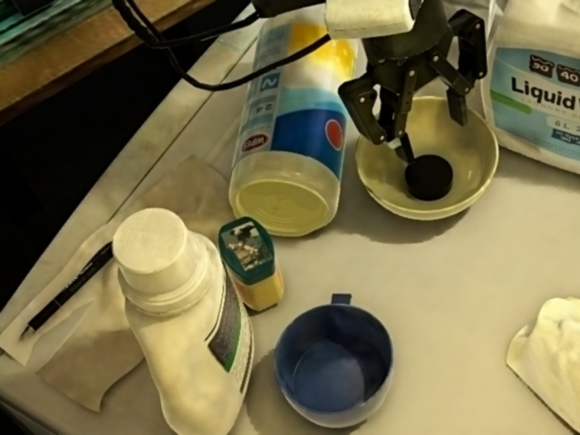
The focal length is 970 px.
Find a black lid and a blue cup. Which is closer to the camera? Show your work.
Black lid: pixel (429, 178), depth ≈ 98.0 cm
Blue cup: pixel (348, 380), depth ≈ 88.8 cm
Compare the depths: 88.8 < 98.0
Answer: blue cup
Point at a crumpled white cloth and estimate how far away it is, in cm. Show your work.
Position in the image: (570, 328)
Endpoints: (562, 299), (576, 431)
Size in the image = sqrt((576 - 562)^2 + (431 - 299)^2) = 133 px
Real size ≈ 11.9 cm
Depth = focal length * real size / size in the image = 970 * 11.9 / 133 = 86.8 cm
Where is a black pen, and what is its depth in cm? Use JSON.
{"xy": [53, 304], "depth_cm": 94.8}
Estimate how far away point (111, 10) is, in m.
1.433
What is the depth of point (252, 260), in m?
0.879
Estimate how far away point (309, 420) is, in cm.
87.4
